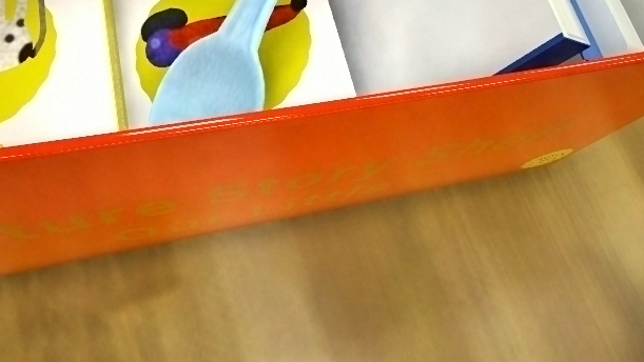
distance camera the surface at [422, 125]
(Unit: centimeters) Return JSON. -> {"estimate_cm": 11}
Which is the closer of the two, the surface at [33, 352] or the surface at [421, 361]? Return JSON. -> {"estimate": "surface at [33, 352]"}
For my depth test, please say which of the surface at [58, 343] and the surface at [583, 169] is the farther object. Return JSON. -> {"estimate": "surface at [583, 169]"}
For this image, determine the depth of the surface at [233, 206]. (Unit: centimeters) Return JSON. -> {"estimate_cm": 14}
